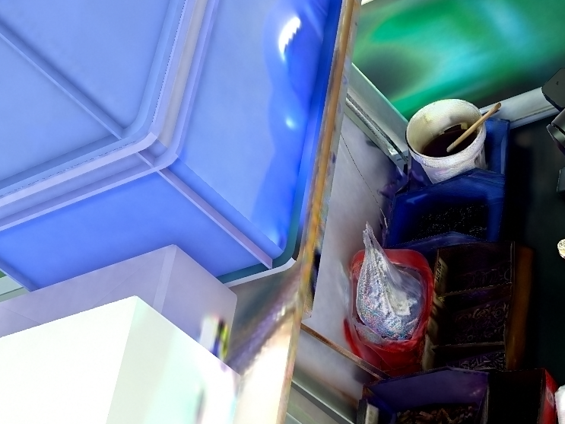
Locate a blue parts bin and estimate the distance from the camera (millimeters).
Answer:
[416,396], 1962 millimeters

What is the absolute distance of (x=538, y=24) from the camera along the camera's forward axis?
7.794ft

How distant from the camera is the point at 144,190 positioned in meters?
1.52

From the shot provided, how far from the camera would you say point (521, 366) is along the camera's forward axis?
1.94 m

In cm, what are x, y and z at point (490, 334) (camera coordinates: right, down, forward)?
(31.8, 18.7, 201.5)

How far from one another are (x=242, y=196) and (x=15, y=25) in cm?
35.1

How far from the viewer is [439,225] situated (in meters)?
2.20

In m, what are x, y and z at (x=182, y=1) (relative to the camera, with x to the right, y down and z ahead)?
(-0.116, -0.244, 1.534)

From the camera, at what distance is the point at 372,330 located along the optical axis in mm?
2004

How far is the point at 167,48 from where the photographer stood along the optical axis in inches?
58.55

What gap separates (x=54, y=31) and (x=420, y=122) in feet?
3.21

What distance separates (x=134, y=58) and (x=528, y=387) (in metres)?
0.81

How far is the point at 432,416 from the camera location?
6.420 feet

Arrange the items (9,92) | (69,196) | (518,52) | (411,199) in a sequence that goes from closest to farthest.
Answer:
(9,92) → (69,196) → (411,199) → (518,52)

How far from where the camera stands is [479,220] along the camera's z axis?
7.101 ft

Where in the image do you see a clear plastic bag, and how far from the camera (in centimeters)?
[382,307], 198.9 centimeters

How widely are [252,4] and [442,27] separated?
94.8 centimetres

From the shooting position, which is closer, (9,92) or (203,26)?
(9,92)

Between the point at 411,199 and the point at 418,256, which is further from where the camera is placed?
the point at 411,199
